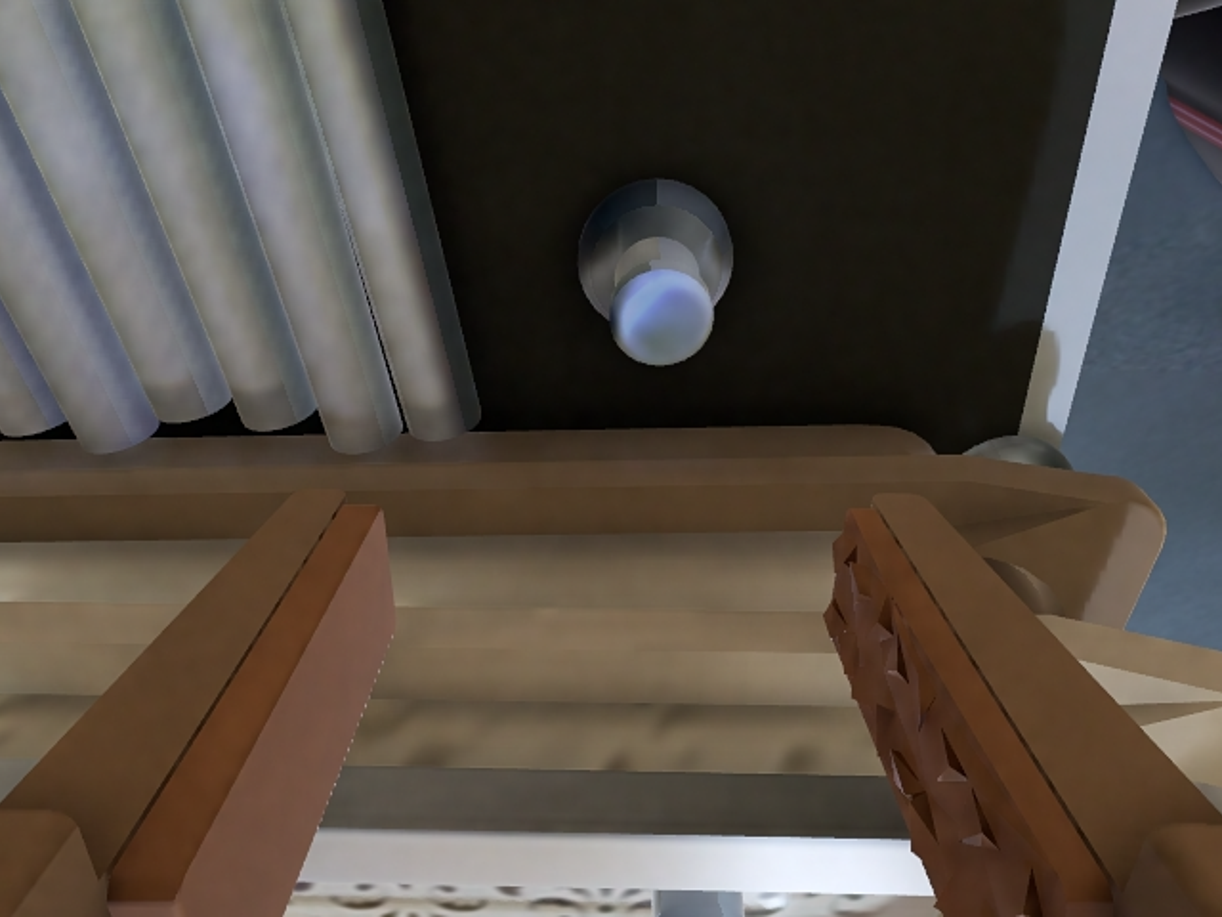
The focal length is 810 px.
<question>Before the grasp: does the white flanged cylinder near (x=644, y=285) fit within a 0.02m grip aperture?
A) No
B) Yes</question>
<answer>A</answer>
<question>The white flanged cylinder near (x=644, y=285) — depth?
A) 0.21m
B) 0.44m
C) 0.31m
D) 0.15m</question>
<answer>D</answer>
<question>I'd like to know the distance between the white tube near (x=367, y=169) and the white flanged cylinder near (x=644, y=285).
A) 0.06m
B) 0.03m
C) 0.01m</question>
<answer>A</answer>
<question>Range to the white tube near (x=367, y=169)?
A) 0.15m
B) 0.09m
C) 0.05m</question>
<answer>A</answer>
